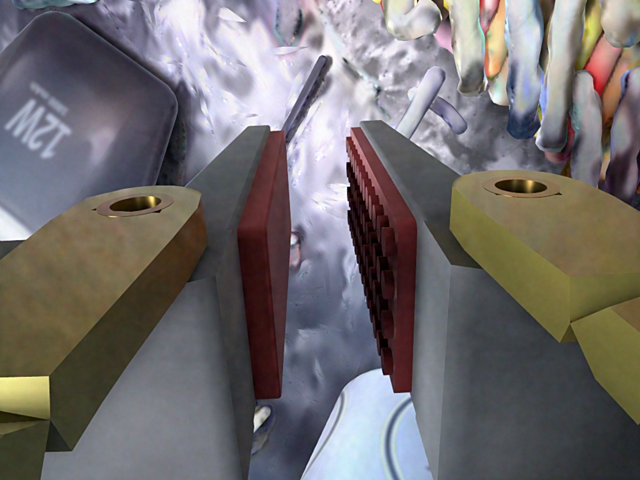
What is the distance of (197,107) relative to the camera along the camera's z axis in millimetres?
231

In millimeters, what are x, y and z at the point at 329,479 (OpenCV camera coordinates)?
(4, 95, 202)

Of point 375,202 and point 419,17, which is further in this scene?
point 419,17

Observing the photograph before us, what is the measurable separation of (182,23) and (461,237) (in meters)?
0.209

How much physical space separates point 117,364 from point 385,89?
0.187 meters

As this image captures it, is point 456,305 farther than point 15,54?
No

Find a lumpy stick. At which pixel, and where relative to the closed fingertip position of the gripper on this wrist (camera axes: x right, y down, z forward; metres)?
[522,17], offset (0.051, -0.044, 0.022)

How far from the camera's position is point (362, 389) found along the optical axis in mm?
247

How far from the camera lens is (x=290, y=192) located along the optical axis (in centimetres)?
23.4

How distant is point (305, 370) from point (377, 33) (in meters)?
0.178

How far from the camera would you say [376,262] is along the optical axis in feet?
0.201

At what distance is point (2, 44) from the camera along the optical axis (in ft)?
0.839

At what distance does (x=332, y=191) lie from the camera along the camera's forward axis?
0.226 metres

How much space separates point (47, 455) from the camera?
0.044 metres

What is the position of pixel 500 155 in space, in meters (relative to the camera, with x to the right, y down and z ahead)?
(0.069, -0.032, 0.193)

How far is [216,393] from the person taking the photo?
0.042 meters

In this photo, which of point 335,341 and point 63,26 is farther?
point 335,341
